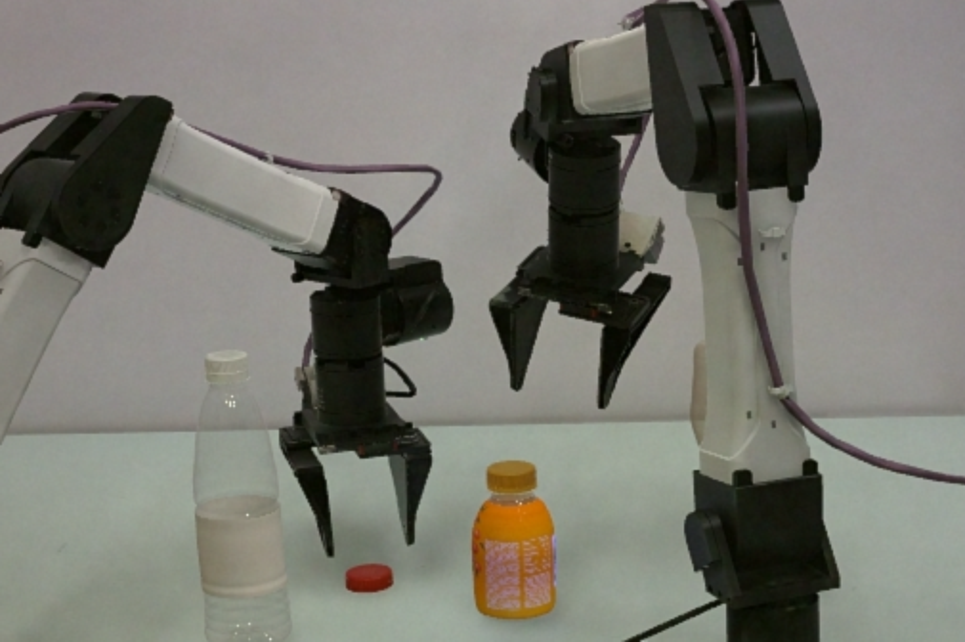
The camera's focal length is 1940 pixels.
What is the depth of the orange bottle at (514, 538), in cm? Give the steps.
Physical span: about 10.5 cm
Edge pixels: (514, 489), (514, 622)
Span in pixels = 622 - 489 = 133 px
Depth = focal length * physical span / span in pixels = 1940 * 10.5 / 133 = 153.2 cm
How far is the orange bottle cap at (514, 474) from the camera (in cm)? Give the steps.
Physical span: about 4.0 cm
Edge pixels: (485, 474), (536, 474)
Span in pixels = 536 - 485 = 51 px
Depth = focal length * physical span / span in pixels = 1940 * 4.0 / 51 = 152.2 cm
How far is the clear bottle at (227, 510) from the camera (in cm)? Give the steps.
Physical span: about 6.4 cm
Edge pixels: (195, 514), (280, 506)
Span in pixels = sqrt((280 - 195)^2 + (514 - 506)^2) = 85 px
Depth = focal length * physical span / span in pixels = 1940 * 6.4 / 85 = 146.1 cm
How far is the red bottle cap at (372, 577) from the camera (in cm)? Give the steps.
Physical span: about 3.8 cm
Edge pixels: (346, 577), (393, 577)
Span in pixels = 393 - 346 = 47 px
Depth = focal length * physical span / span in pixels = 1940 * 3.8 / 47 = 156.9 cm
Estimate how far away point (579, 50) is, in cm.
144.0
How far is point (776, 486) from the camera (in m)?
1.280
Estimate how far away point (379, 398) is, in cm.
160.2
